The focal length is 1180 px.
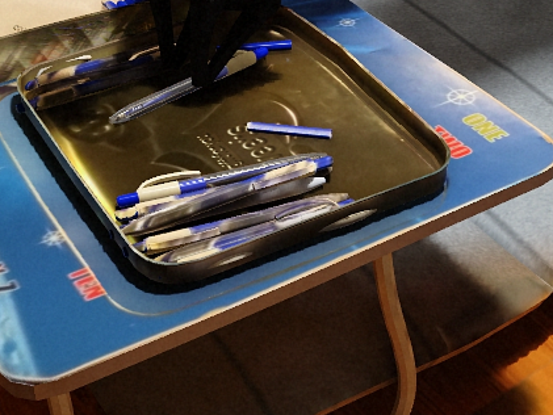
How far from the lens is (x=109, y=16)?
862 mm

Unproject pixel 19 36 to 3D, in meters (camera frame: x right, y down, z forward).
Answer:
(-0.180, -0.119, 0.836)

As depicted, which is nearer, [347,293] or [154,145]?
[154,145]

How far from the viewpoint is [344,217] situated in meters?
0.705

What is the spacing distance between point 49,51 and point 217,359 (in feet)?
0.833

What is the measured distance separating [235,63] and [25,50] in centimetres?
14.8

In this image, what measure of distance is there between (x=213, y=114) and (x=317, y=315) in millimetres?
192

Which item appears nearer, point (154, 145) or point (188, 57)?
point (154, 145)

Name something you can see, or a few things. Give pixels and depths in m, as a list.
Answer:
- pen [183,214]: 0.700 m

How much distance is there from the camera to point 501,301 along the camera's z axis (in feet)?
3.070

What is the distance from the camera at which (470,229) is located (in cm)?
100.5

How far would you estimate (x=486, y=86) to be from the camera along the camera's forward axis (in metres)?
1.142

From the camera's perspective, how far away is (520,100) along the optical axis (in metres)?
1.120

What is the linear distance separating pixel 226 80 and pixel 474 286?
267 millimetres

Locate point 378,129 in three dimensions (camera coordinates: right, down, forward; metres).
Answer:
(0.069, -0.053, 0.794)

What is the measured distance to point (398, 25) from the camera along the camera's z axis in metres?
1.237

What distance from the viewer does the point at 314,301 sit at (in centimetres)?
92.0

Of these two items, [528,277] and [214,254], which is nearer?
[214,254]
